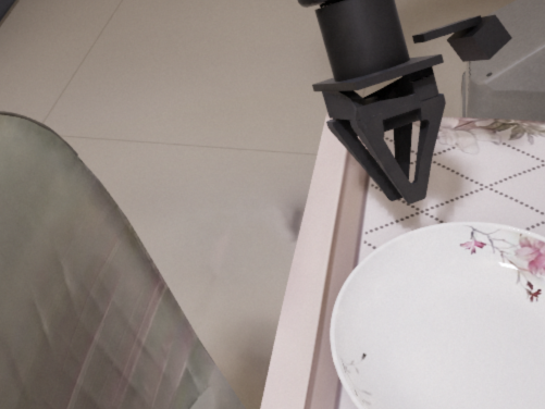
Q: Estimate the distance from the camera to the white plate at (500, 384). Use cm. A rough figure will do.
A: 55
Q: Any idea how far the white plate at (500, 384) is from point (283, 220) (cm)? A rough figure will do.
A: 119
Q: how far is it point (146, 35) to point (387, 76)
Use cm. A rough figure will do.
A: 186
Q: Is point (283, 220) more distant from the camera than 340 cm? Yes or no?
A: No
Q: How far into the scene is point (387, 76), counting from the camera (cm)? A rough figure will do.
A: 53
